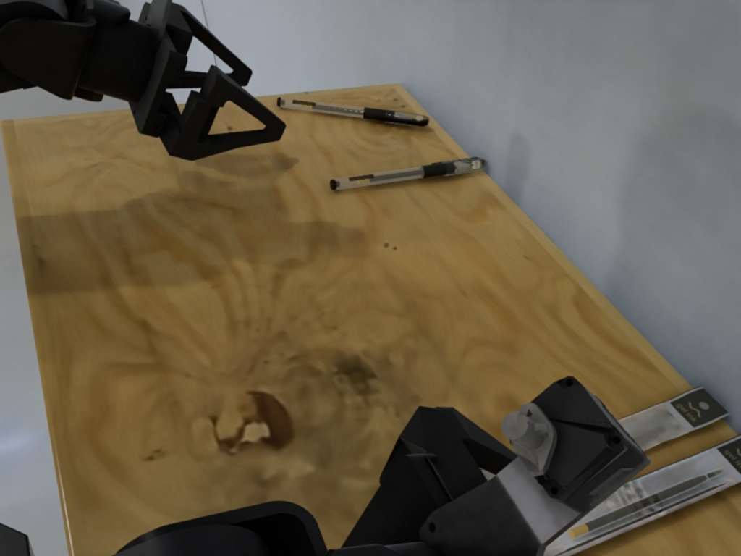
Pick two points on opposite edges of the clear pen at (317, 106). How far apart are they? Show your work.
True span ≈ 10.6 cm
Edges: (277, 101), (385, 115)
Span in the image = √((385 − 277)² + (115 − 101)²) = 109 px
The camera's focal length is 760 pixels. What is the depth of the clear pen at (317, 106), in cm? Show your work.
Distance = focal length × true span ÷ span in the image = 760 × 10.6 ÷ 109 = 73.9 cm
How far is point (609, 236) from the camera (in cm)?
55.8
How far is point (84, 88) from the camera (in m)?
0.543
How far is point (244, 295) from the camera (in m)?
0.532
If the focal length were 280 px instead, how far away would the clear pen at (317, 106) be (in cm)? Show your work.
Distance = focal length × true span ÷ span in the image = 280 × 10.6 ÷ 109 = 27.2 cm
